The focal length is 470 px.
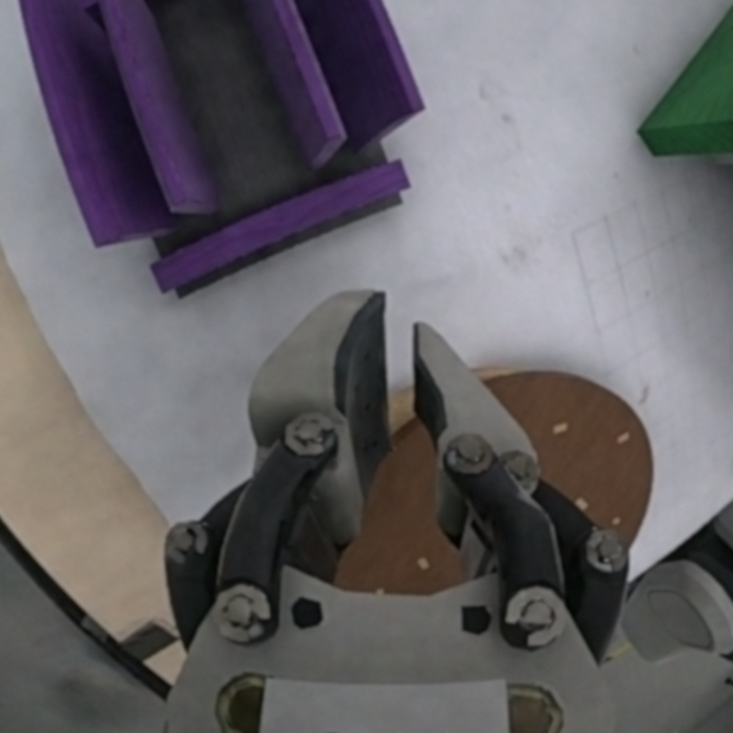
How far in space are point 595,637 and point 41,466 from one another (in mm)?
226

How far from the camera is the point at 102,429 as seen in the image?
0.164 meters

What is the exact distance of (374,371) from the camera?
0.356 feet

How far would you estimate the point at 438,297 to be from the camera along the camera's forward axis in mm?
173

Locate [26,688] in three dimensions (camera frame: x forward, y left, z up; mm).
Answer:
(986, 1136, -1047)

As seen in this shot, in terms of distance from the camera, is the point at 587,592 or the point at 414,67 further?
the point at 414,67

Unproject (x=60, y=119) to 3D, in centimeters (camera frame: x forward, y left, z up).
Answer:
(7.2, 6.4, 5.0)

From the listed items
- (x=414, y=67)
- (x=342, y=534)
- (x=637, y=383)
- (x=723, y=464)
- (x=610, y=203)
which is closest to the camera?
(x=342, y=534)

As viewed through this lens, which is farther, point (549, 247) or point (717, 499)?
point (717, 499)

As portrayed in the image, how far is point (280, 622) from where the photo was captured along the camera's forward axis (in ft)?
0.212

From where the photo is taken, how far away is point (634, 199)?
0.576ft

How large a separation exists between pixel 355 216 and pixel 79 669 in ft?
4.973

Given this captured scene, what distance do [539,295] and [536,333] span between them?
0.053ft

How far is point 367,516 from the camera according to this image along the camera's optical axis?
175mm

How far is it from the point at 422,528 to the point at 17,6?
0.881 ft

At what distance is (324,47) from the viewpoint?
0.382ft

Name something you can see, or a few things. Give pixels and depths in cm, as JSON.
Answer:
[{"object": "rack", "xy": [204, 146], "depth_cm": 13.6}]

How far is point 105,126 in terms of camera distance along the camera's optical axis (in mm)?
93
